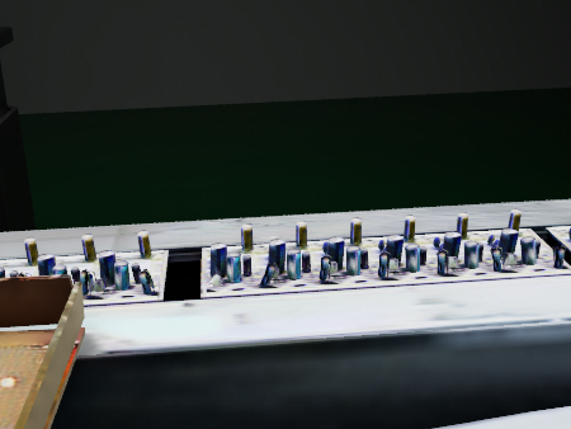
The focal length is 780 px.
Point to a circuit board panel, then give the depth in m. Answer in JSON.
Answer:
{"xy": [322, 265], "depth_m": 0.441}

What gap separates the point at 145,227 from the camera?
53.1cm

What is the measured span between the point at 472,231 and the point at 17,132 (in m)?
0.55

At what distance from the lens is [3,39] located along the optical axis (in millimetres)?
807

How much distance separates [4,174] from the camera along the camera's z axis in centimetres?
79.5

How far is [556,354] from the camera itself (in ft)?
1.30

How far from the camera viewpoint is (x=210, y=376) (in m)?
0.38

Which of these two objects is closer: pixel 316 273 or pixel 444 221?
pixel 316 273

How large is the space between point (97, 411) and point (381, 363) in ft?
0.47

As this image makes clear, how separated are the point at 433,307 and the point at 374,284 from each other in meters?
0.04

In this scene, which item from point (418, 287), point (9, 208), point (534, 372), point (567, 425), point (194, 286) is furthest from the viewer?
point (9, 208)

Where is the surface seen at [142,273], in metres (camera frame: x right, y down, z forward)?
(-0.080, 0.033, 0.434)

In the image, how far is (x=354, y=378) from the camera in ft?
1.28

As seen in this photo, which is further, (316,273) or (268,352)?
(316,273)

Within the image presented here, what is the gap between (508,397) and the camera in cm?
40.4

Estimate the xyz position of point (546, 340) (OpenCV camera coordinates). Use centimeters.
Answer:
(13.2, 6.4, 39.3)

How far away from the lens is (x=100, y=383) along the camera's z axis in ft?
1.24

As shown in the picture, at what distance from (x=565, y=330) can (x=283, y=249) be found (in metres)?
0.16
